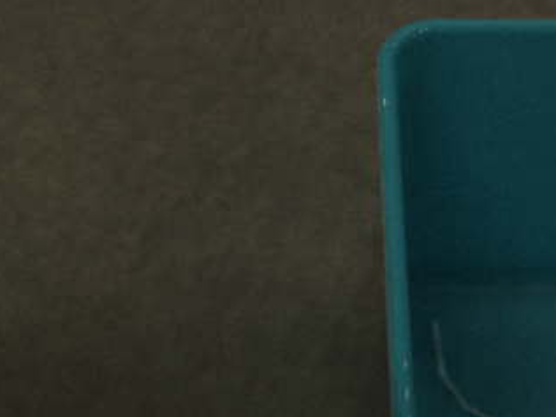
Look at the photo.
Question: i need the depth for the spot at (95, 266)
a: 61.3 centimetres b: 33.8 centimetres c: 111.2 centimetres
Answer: b

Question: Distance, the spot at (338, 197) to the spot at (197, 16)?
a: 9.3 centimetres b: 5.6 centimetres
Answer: a

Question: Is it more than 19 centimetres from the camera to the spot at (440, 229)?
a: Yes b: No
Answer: a

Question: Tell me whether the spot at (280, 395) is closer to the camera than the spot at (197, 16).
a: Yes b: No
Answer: a

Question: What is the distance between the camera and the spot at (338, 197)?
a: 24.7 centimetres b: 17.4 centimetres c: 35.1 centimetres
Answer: c

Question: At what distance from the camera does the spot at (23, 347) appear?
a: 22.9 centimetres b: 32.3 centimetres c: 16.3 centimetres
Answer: b

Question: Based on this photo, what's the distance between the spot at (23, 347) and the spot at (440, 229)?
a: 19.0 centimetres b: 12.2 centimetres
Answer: b

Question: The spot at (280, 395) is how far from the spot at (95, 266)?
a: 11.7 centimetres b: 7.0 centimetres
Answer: b

